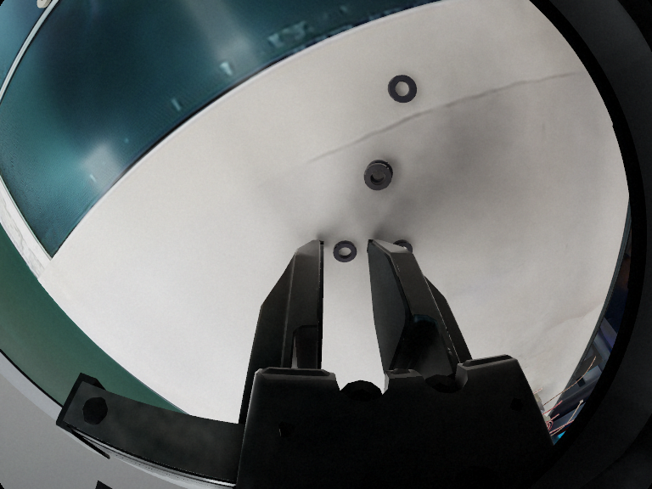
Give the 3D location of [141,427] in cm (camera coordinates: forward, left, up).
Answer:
(2.7, 2.6, -2.6)

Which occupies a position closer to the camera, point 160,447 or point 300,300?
point 160,447

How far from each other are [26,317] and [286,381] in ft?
1.113

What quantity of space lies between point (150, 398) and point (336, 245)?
0.258 m

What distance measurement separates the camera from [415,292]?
6.4 centimetres

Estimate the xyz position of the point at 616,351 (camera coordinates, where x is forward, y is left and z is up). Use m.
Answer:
(0.008, -0.016, -0.006)

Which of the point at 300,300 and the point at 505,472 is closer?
the point at 505,472

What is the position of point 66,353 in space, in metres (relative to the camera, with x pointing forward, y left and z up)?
(0.184, 0.271, -0.114)

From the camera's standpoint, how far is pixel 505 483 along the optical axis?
16 mm

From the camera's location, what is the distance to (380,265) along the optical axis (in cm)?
8.6

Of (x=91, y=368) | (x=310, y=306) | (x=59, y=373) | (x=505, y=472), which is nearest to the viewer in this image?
(x=505, y=472)

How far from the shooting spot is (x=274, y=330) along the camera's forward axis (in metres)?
0.063

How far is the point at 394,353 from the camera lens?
0.216 ft

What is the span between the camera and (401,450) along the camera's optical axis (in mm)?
21

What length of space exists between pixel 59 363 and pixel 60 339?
92 mm

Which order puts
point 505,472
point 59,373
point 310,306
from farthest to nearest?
point 59,373
point 310,306
point 505,472

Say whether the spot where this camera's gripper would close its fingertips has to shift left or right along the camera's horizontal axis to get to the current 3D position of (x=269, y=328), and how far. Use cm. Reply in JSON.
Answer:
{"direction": "left", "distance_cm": 2.2}

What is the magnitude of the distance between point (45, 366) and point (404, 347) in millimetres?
464

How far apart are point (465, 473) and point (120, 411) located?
0.151ft

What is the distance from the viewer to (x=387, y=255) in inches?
3.21

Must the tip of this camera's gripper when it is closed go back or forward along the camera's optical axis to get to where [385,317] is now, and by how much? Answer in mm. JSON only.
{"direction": "back", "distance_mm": 33}

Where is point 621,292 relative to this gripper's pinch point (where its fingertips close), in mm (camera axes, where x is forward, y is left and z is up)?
(765, -1593, -259)

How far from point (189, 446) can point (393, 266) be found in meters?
0.063

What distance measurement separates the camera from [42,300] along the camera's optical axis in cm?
14.2

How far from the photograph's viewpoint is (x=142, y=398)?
0.703 feet

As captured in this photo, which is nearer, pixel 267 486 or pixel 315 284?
pixel 267 486

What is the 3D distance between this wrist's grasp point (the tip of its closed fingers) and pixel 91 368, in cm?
29.2
